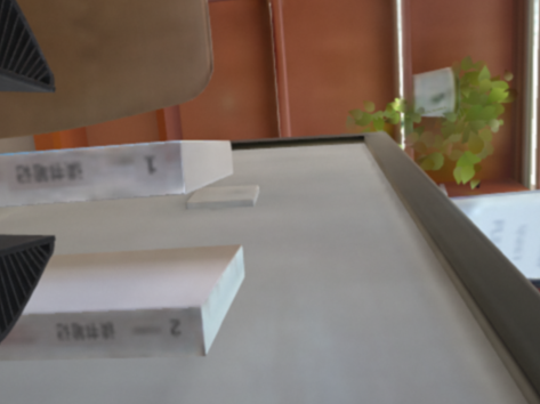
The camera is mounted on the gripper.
**Question:** Next target the spot at pixel 190,184: what gripper-frame move gets the fingertips there? Round it.
**Answer:** Head 2 in right, 0 in down and 3 in forward.

**Question:** In the hand cam, gripper up or down to aim squarely at the spot at pixel 83,150?
**Answer:** It has to go up to point at the spot at pixel 83,150.

**Question:** At what distance from the camera does the white book seen at 97,179 appear? Round it.
**Answer:** The depth is 10 in.

